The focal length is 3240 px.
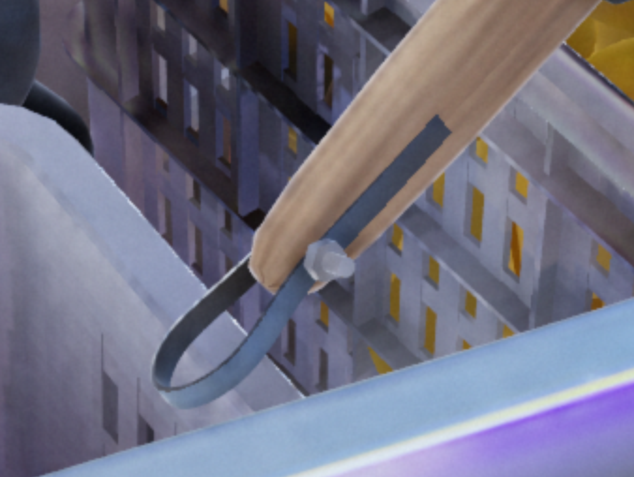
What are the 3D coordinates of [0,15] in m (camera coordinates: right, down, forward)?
(-0.100, -0.070, 1.025)

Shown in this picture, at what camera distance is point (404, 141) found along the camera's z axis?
18.91 inches

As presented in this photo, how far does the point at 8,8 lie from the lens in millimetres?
1028

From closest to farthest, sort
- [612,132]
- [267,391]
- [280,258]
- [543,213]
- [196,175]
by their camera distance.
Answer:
[280,258] → [267,391] → [612,132] → [543,213] → [196,175]

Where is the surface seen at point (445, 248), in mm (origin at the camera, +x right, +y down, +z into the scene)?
(39, 3, 988)

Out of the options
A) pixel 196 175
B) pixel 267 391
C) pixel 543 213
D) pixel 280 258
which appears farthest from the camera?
pixel 196 175

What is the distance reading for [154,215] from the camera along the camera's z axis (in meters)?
1.169

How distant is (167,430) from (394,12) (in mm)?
168

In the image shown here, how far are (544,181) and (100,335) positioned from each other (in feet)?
0.452

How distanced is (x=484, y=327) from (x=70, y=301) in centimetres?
18.1

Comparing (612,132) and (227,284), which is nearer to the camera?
(227,284)

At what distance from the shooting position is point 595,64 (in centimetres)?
93.8

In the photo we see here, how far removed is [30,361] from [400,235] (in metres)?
0.171

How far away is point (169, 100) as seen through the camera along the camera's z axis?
1109 millimetres

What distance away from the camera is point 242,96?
3.432ft

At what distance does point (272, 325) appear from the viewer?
472 mm

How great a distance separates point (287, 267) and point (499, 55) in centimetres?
4.6

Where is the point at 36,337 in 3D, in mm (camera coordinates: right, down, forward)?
(-78, 27, 902)

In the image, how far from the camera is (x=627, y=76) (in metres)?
0.928

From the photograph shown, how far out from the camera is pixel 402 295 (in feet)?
3.408

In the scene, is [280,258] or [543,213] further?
[543,213]

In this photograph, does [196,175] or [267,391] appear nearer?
[267,391]

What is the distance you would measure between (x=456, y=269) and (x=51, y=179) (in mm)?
178
